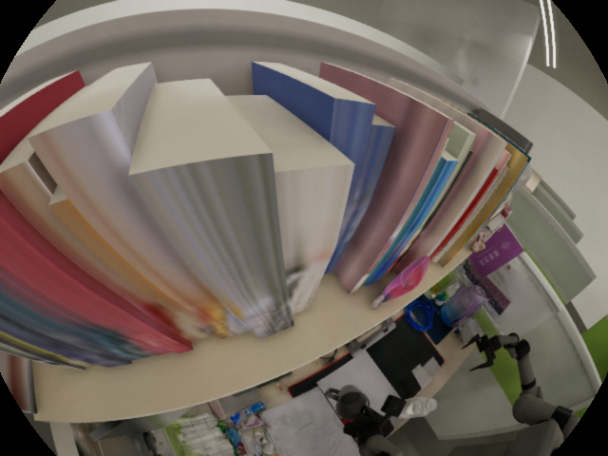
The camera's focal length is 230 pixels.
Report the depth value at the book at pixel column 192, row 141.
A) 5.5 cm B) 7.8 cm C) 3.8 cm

B

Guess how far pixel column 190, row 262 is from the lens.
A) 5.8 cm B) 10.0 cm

B

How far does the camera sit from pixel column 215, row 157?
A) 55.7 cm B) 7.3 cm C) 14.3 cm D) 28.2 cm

B

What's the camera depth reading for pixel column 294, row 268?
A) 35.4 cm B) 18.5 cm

B

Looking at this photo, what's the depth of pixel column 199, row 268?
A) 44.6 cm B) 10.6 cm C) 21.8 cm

B

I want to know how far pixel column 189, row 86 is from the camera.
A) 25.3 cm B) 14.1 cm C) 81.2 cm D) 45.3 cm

B

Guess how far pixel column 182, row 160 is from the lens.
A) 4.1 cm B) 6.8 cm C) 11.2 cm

B

